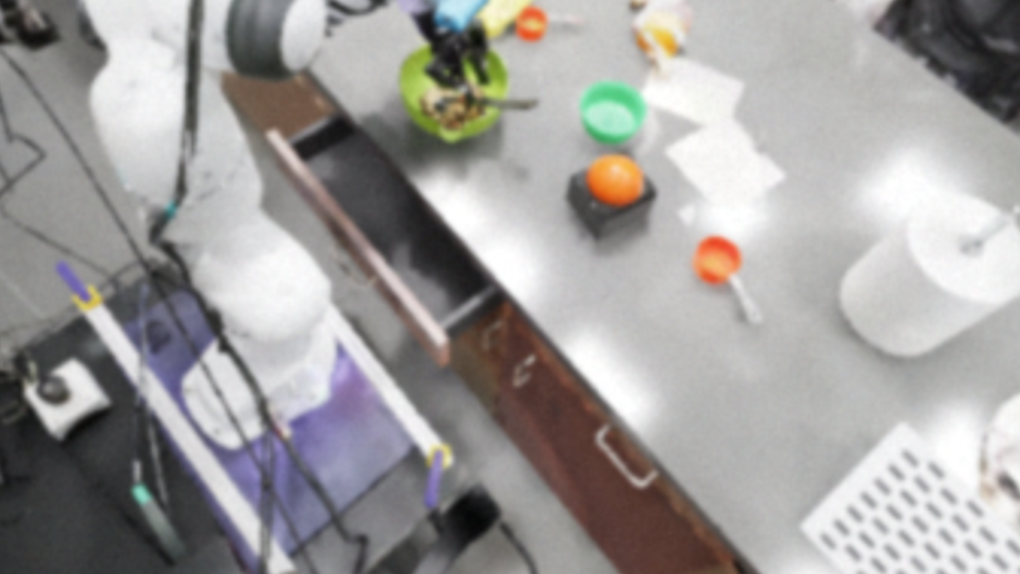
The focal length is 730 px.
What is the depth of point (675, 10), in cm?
140.6
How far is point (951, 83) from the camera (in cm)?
143.7
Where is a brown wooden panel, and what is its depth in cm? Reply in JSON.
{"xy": [632, 548], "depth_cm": 147.6}
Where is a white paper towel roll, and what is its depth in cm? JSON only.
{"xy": [900, 271], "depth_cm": 100.0}
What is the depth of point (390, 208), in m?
1.340
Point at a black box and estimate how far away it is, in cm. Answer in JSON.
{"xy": [605, 192], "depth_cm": 112.1}
